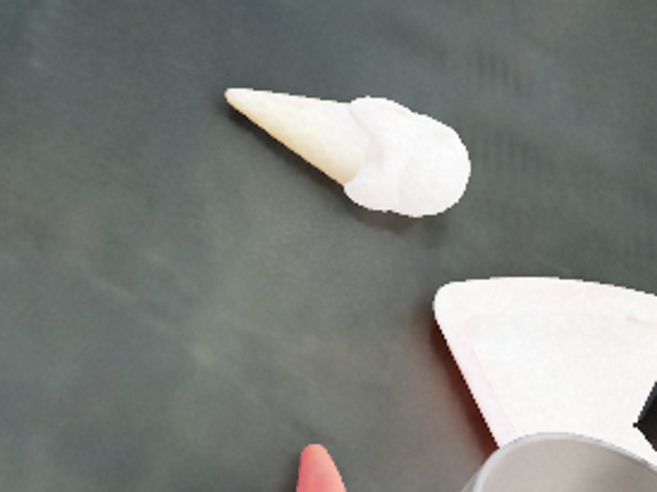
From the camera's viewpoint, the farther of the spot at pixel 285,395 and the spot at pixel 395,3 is the spot at pixel 395,3.
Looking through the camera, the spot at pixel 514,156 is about 42 inches away.
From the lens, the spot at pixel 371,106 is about 38 inches away.
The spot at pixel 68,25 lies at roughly 38 inches from the camera.
